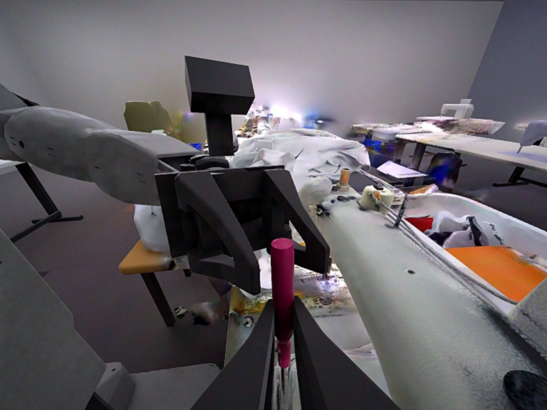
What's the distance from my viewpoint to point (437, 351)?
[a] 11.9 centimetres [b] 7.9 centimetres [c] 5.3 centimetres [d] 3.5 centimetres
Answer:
a
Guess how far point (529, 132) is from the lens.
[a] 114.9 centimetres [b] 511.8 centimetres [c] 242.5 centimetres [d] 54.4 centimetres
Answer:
a
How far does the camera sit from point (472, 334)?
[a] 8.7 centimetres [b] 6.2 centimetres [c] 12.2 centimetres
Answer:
c
